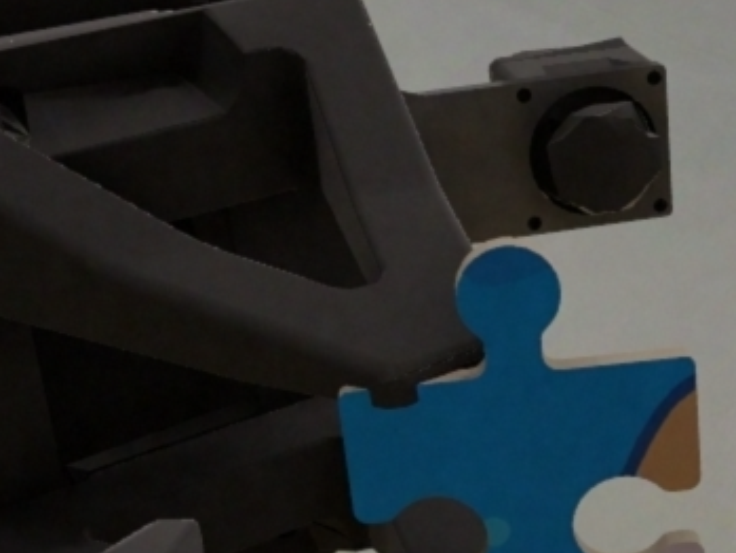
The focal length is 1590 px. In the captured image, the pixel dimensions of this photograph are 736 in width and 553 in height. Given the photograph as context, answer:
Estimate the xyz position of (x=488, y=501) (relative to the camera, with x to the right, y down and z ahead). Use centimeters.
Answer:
(1.0, 1.9, 13.7)

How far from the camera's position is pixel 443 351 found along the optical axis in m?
0.14

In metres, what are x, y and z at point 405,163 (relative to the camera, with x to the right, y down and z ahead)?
(0.004, -0.012, 0.168)

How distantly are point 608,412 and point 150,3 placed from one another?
10.7 cm

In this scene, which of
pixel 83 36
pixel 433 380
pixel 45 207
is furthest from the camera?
pixel 83 36

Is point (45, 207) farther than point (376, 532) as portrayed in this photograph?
No

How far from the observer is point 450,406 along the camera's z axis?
0.13 m

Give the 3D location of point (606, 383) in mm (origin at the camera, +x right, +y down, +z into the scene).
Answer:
(20, 9, 133)

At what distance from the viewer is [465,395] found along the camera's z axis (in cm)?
13.4

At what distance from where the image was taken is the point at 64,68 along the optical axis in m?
0.18

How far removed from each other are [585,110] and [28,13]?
8.7 centimetres

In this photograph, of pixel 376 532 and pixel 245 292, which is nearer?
pixel 245 292

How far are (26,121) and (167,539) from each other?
0.10 metres

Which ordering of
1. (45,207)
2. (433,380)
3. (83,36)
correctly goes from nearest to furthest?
(433,380), (45,207), (83,36)

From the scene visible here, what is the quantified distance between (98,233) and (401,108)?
1.58 inches

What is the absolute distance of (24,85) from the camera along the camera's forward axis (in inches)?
7.19

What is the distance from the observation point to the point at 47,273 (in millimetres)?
155

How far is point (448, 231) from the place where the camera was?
0.510 feet

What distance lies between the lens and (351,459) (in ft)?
0.45

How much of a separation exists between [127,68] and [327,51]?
0.93 inches

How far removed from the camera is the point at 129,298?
5.87 inches

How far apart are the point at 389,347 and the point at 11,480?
0.260ft

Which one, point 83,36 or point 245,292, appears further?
point 83,36
